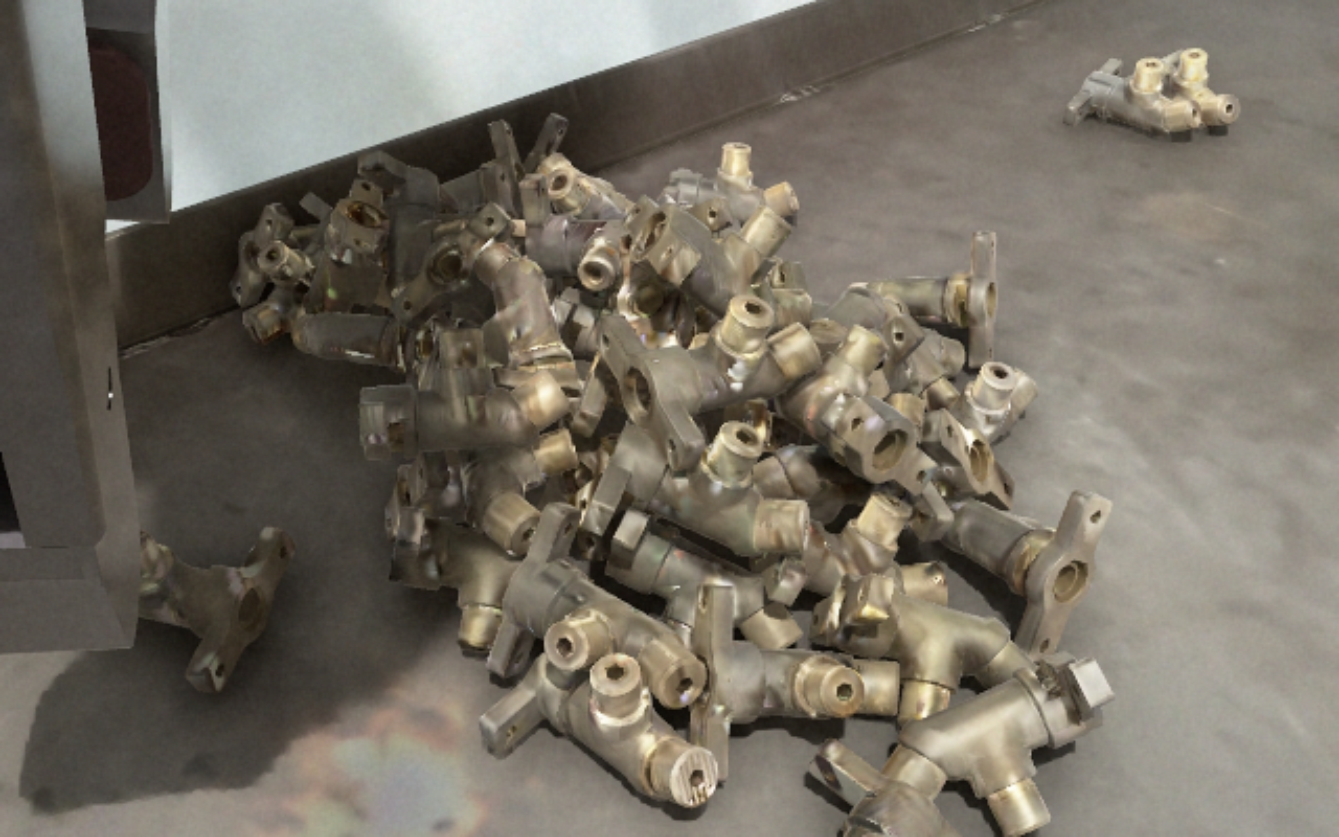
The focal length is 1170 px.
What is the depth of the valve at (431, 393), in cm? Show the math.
Physical size ~ 3.9 cm
Endpoints: (359, 400), (556, 382)
Size in pixels = sqrt((556 - 359)**2 + (400 - 382)**2) = 198 px
Distance from the camera = focal length * physical size / size in pixels = 1170 * 3.9 / 198 = 23.0 cm
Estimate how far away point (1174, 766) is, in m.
0.225
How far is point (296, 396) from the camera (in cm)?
31.2
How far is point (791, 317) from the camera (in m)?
0.252
